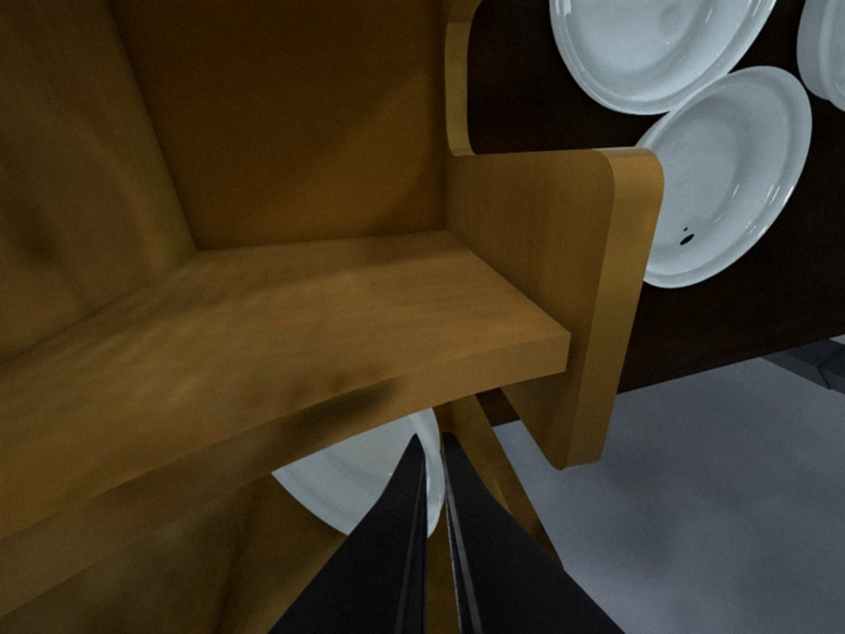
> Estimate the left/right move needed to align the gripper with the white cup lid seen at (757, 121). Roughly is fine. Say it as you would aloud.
right six inches
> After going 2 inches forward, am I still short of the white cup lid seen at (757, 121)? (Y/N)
Y
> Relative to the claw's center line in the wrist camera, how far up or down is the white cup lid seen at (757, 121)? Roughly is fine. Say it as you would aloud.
up four inches
